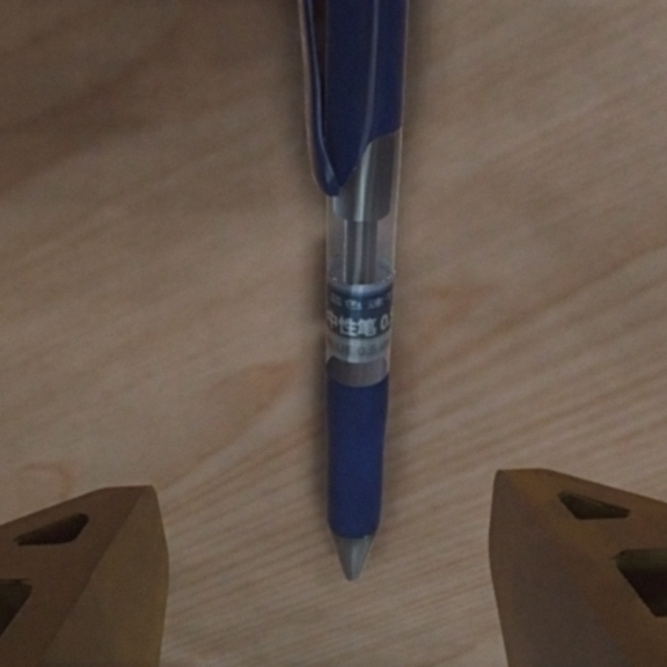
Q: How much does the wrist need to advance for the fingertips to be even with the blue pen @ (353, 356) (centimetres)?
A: 4.9 centimetres.
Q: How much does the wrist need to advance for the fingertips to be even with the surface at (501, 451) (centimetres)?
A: 6.1 centimetres.
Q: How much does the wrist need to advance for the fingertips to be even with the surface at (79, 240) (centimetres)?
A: 6.0 centimetres.
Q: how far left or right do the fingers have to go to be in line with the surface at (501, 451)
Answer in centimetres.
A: 3.5 centimetres to the right.
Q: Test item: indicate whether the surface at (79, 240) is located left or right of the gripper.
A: Left.
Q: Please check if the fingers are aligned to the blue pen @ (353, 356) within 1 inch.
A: Yes.
